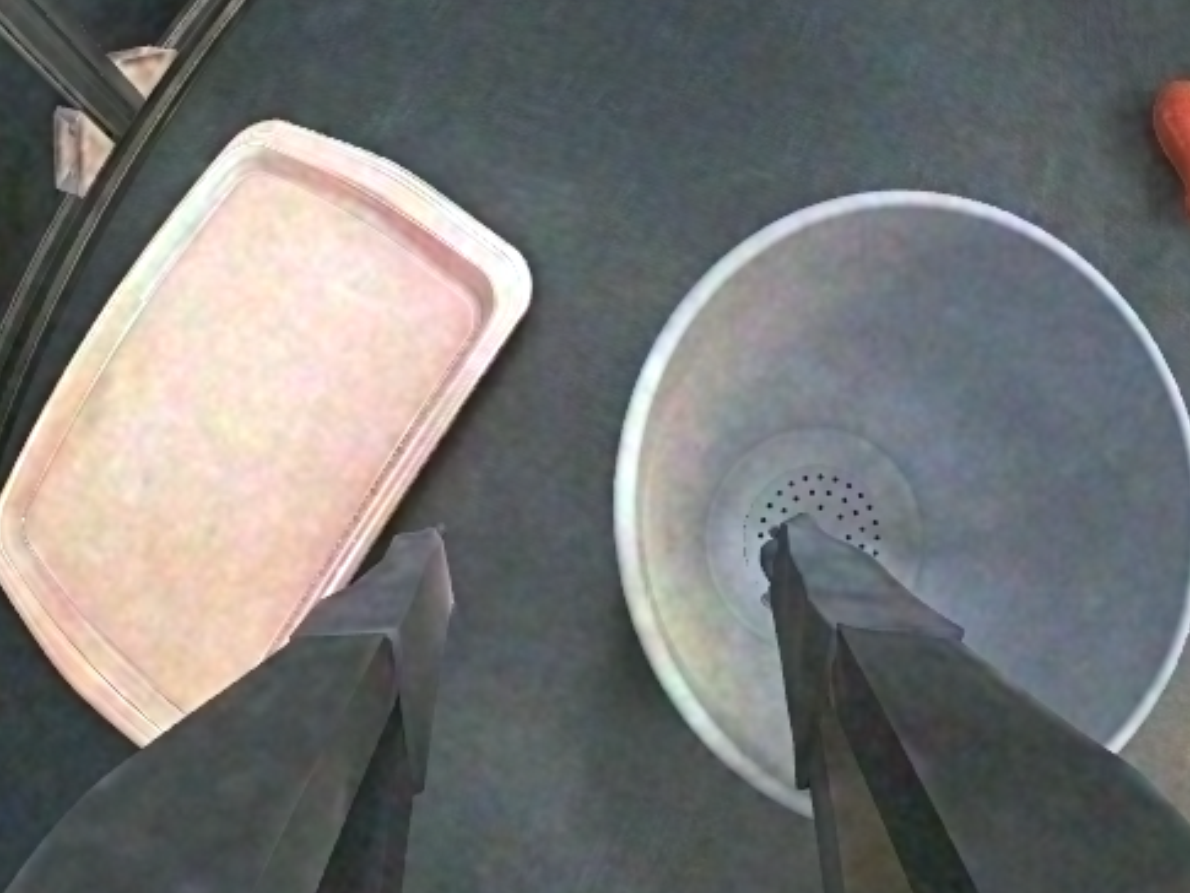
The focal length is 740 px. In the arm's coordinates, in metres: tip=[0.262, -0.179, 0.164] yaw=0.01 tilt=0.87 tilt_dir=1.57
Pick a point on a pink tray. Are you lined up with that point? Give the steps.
Pink tray: at (280, 315)
Going straight down, the gripper lands at: (619, 564)
Offset right in the image ≈ -0.124 m
Offset up in the image ≈ 0.084 m
Image right, in the arm's axes = (cos(yaw), sin(yaw)) = (cos(0.01), sin(0.01)) = (1.000, 0.010)
Image up, in the arm's axes = (-sin(yaw), cos(yaw)) = (-0.010, 1.000)
Move = offset right × image right + offset up × image up = -0.124 × (1.000, 0.010) + 0.084 × (-0.010, 1.000) = (-0.125, 0.083) m
New position = tip + move = (0.262, -0.179) + (-0.125, 0.083) = (0.137, -0.096) m
Distance to move = √((-0.125)² + 0.083²) = 0.150 m
Lined up (within 0.02 m)? 0.150 ≥ 0.02, so no
